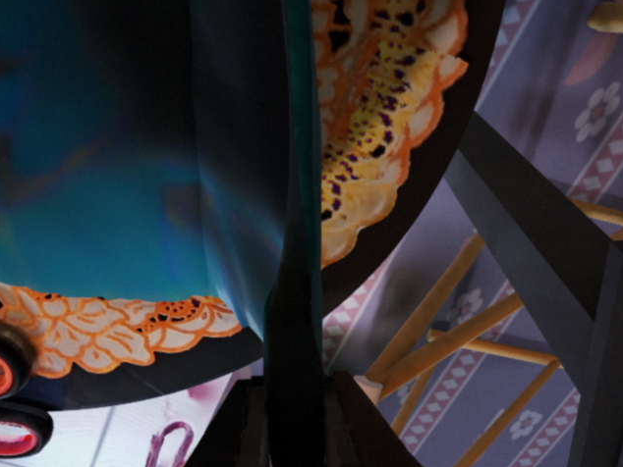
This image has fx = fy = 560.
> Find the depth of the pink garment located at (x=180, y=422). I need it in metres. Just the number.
0.57
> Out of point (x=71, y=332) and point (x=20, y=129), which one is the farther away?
point (x=71, y=332)
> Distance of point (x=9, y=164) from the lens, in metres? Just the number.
0.22
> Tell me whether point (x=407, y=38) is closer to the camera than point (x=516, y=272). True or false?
True.
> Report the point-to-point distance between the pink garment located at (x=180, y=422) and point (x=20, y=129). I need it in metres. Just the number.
0.42
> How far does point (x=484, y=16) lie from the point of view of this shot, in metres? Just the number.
0.21
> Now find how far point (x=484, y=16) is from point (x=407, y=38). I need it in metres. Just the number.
0.03
